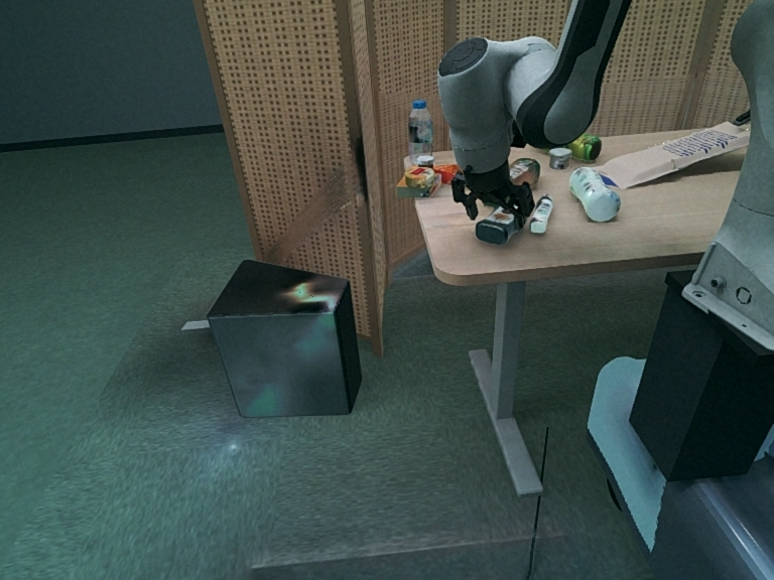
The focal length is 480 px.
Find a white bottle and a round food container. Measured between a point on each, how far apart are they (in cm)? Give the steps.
White bottle: pixel (589, 191), depth ≈ 95.8 cm
Round food container: pixel (425, 174), depth ≈ 108.8 cm
Difference in the image plane ≈ 32.1 cm
Depth difference = 108.8 − 95.8 = 13.0 cm
Total distance = √(difference in the image plane² + depth difference²) = √(32.1² + 13.0²) = 34.6 cm
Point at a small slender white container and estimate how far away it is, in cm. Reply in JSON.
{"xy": [544, 199], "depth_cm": 99.6}
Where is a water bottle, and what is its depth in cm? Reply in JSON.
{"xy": [418, 136], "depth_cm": 126.7}
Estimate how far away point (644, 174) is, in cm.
110.5
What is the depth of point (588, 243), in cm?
88.9
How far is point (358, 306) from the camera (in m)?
1.718
